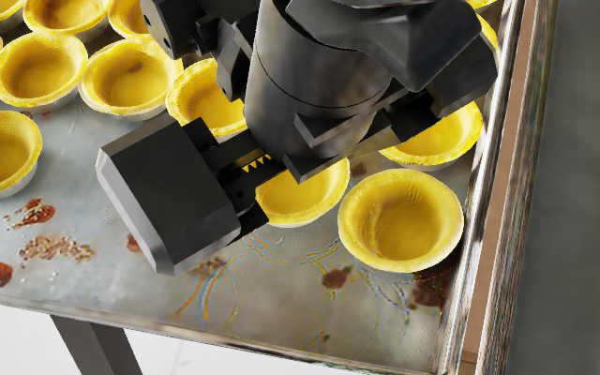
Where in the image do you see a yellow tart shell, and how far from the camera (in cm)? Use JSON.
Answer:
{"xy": [112, 82], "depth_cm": 62.9}

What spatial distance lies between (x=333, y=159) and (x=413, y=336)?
4.83 inches

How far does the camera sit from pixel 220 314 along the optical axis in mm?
523

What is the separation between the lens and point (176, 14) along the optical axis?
1.366 feet

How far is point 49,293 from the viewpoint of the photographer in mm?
543

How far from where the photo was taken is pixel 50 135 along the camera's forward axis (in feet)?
2.016

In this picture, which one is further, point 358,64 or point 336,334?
point 336,334

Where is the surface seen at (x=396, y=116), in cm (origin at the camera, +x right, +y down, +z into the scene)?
(4.6, -3.4, 47.5)

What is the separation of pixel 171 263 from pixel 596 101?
1.002 ft

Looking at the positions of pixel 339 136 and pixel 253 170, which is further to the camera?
pixel 253 170

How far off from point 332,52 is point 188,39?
0.106 m

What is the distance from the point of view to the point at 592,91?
60.0 centimetres

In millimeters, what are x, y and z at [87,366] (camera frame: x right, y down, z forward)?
(-186, 156, 868)

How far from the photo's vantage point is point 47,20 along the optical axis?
672 millimetres

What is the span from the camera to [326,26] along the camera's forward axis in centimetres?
32.8

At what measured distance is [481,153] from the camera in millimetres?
565

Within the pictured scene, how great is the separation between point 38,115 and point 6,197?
6.5cm

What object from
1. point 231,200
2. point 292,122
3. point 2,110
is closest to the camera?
point 292,122
